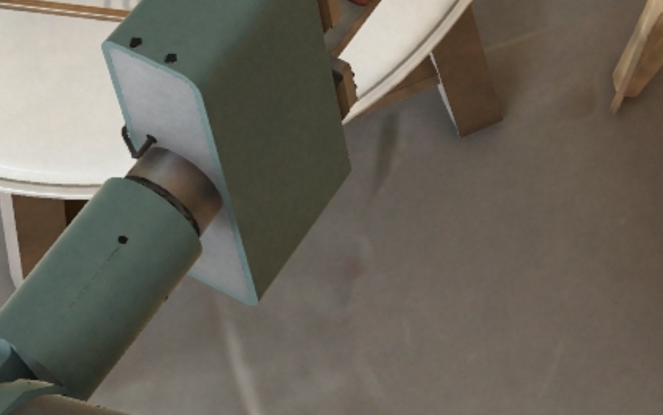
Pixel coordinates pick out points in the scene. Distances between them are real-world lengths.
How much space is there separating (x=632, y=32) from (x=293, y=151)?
926 mm

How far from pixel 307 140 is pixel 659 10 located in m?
0.619

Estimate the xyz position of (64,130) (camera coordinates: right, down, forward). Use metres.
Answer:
(-0.142, -0.041, 1.418)

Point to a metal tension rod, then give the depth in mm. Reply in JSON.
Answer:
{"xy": [119, 16], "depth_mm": 1332}

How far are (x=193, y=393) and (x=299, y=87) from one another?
86.8cm

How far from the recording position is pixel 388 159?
192.1 centimetres

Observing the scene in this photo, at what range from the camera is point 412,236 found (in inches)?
75.12

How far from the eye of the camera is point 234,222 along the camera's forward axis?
3.396 feet

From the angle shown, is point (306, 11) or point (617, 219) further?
point (617, 219)

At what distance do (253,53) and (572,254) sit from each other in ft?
3.086

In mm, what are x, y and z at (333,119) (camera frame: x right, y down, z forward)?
(1, -36, 1075)

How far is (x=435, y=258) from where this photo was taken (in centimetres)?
190.4

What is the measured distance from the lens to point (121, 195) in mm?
1004

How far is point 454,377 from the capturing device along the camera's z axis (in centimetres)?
188.4

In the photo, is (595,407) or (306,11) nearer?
(306,11)

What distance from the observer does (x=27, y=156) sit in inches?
55.68

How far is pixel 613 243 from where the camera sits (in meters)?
1.907

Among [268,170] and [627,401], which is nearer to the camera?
[268,170]
